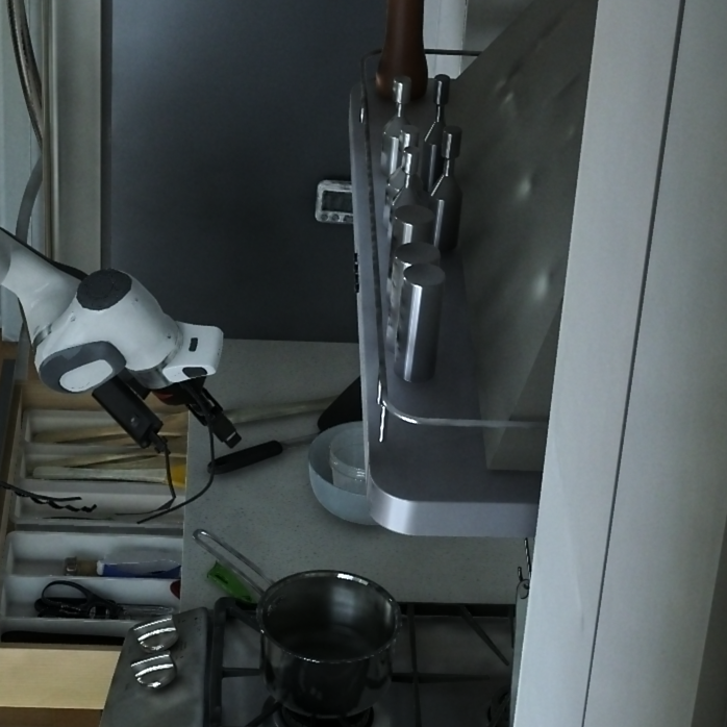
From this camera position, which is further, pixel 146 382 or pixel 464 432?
pixel 146 382

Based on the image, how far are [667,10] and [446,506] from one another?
0.687 metres

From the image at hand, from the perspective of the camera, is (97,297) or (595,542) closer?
(595,542)

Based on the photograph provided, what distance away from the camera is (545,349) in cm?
225.2

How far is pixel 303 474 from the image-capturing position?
11.778 feet

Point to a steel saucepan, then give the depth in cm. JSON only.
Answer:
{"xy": [340, 615], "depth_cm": 320.6}

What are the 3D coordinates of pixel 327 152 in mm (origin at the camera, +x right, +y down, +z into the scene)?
(-51, -301, 3694)

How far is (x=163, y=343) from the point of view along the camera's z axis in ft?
10.998

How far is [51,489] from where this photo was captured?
146.94 inches

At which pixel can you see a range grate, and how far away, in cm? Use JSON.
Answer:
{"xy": [429, 609], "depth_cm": 330.1}

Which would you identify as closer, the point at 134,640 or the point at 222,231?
the point at 134,640

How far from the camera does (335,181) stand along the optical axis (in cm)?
370.1

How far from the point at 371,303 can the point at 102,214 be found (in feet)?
4.527

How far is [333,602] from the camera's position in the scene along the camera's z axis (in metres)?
3.196

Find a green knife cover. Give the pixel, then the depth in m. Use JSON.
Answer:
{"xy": [233, 583], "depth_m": 3.369}

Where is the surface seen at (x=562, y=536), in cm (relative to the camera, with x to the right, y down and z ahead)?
(15.8, 13.7, 204.7)

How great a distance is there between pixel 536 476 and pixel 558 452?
6.46 inches

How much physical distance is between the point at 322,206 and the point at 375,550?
21.43 inches

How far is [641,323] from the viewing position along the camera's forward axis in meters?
1.713

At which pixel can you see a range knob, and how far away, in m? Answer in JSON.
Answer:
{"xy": [163, 668], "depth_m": 3.182}

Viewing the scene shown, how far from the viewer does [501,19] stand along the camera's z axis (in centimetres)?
291.6
